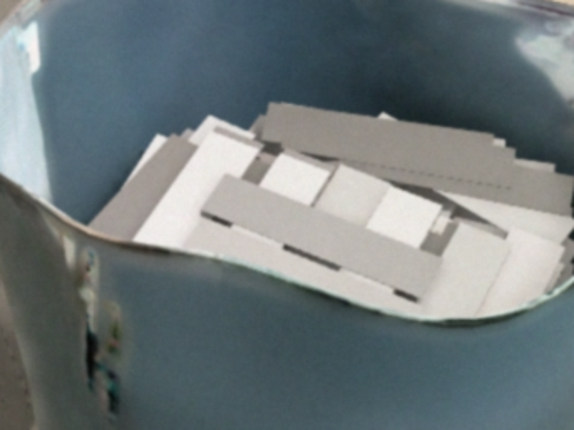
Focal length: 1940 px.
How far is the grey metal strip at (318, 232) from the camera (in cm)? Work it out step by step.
Physical size ≈ 15.2 cm
Endpoints: (212, 190), (433, 279)
Size in pixels = √((433 − 212)² + (279 − 190)²) = 238 px
Distance from the camera = focal length × physical size / size in pixels = 1940 × 15.2 / 238 = 123.9 cm
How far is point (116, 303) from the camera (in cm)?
106.4
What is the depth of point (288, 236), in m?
1.22
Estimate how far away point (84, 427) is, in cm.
114.5
